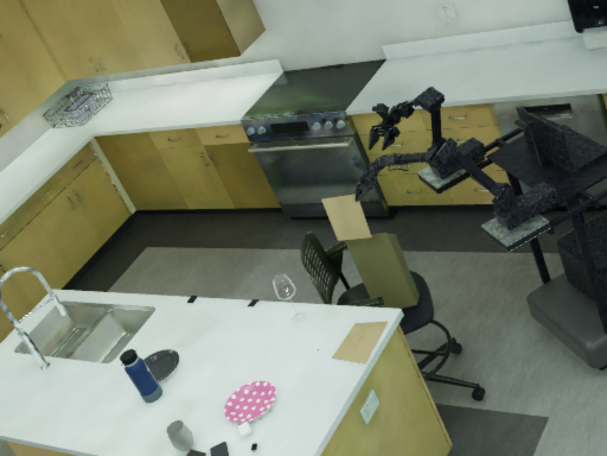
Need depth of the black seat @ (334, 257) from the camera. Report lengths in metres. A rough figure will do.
4.8 metres
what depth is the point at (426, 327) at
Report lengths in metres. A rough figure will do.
5.3 metres
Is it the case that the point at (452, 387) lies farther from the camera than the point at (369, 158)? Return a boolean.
false
